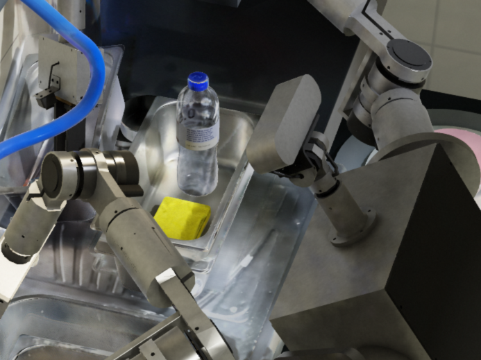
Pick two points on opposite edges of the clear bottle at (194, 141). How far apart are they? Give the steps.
Actual size ~ 6.2 cm
Opposite edges: (177, 141), (218, 141)
Size in pixels = 218 - 177 = 41 px
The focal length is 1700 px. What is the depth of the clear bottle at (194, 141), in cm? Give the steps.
Depth = focal length * actual size / size in pixels = 1700 * 6.2 / 41 = 257.1 cm
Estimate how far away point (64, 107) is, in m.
2.57
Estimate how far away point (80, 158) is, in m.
1.76
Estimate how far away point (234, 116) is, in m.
2.62
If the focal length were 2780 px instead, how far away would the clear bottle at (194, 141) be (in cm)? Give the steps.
Depth = focal length * actual size / size in pixels = 2780 * 6.2 / 41 = 420.4 cm
